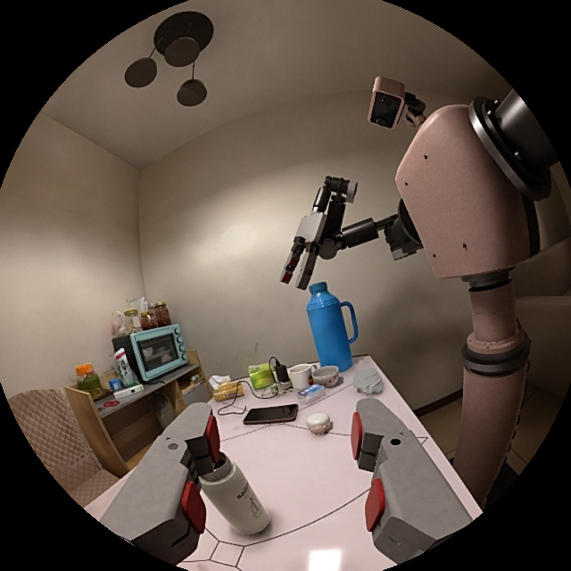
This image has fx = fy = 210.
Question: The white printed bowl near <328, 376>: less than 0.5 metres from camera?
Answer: No

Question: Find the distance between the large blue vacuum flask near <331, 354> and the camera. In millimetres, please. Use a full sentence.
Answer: Relative to the camera, the large blue vacuum flask near <331, 354> sits at a depth of 769 millimetres.

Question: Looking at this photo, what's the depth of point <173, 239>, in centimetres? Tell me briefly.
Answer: Measured from the camera, point <173, 239> is 142.0 centimetres away.

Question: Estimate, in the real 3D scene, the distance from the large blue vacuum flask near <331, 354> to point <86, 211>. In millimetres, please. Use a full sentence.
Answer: The distance of the large blue vacuum flask near <331, 354> from point <86, 211> is about 1787 millimetres.

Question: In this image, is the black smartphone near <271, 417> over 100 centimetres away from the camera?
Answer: No

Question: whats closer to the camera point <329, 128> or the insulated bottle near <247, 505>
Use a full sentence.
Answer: Of point <329, 128> and the insulated bottle near <247, 505>, the lower depth value goes to the insulated bottle near <247, 505>.

